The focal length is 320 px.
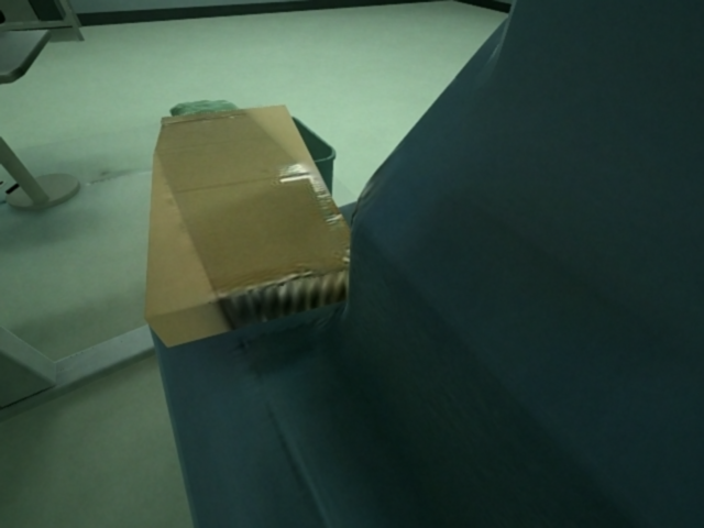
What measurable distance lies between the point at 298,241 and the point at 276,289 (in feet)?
0.191

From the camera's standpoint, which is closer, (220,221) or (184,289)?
(184,289)

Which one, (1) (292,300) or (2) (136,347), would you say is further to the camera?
(2) (136,347)

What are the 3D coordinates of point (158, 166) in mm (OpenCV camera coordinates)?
(-243, -122, 397)

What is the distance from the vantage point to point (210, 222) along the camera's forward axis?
321mm

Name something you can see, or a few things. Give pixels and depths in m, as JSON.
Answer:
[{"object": "flat carton", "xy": [238, 245], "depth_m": 0.298}]

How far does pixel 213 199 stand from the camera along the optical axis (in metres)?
0.349

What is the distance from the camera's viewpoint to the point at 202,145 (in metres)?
0.438

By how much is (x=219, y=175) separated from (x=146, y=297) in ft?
0.616

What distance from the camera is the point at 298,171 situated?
395mm

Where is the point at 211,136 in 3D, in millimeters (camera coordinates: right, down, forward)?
(-203, -184, 457)

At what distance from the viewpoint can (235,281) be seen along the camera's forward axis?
10.52 inches

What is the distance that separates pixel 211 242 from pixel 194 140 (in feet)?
0.768

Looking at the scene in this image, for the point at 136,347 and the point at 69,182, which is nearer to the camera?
the point at 136,347

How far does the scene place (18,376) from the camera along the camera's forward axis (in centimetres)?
52.7

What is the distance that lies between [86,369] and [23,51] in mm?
736

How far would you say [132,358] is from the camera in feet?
2.047

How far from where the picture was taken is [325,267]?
0.280m
